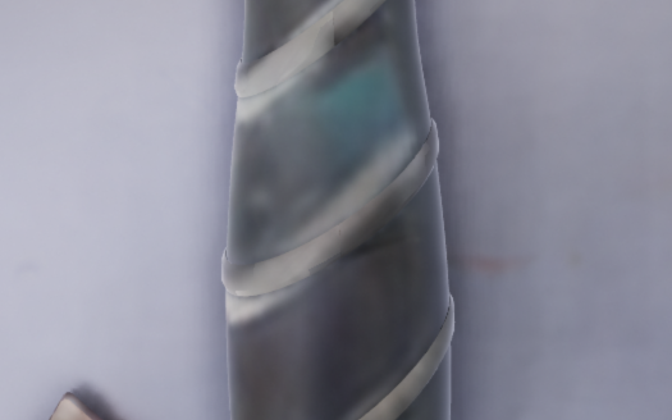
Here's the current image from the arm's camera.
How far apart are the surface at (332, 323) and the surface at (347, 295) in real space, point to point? 0.003 meters.
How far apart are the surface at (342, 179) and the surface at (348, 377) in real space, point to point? 0.021 meters.
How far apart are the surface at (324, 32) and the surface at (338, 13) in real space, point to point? 0.002 meters.
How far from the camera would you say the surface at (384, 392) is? 0.116 meters.
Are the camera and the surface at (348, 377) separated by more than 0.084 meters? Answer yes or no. Yes.
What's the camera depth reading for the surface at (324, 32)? 0.109 meters.
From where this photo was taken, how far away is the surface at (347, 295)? 0.113 meters.
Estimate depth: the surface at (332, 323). 0.113 meters.
